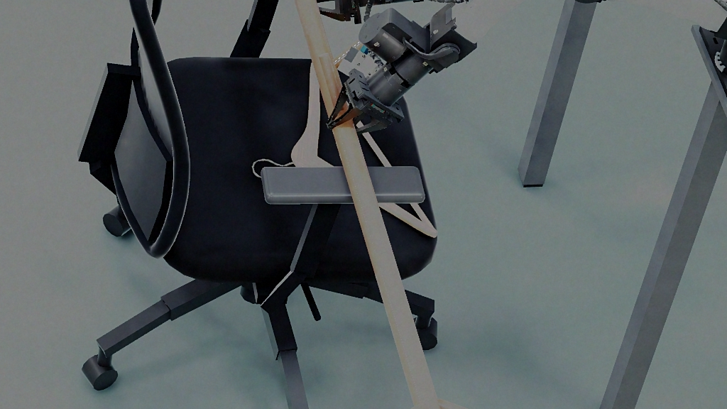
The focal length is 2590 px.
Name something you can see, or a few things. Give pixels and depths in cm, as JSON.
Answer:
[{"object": "light wooden clothes hanger", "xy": [309, 143], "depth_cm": 446.2}]

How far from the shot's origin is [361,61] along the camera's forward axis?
4.192m

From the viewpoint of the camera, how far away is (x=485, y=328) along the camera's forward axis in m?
4.861

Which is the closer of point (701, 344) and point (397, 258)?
point (397, 258)

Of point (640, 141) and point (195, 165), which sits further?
point (640, 141)

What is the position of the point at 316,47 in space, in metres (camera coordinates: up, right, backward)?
(0.259, -0.077, -4.269)

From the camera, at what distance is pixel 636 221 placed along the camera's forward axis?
5.123m

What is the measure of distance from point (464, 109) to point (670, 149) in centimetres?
42.9

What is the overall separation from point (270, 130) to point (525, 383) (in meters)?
0.711

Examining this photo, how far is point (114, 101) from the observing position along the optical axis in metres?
4.296

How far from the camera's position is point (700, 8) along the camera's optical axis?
3992mm

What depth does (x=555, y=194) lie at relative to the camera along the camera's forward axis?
5141 mm

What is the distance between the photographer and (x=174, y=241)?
422.9 cm

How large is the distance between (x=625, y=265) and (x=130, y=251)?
0.965 m

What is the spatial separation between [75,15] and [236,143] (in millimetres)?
955

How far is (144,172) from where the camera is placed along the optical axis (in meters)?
4.238

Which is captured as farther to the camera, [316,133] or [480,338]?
[480,338]

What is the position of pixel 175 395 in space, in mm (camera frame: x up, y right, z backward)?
(-341, -337, -4633)
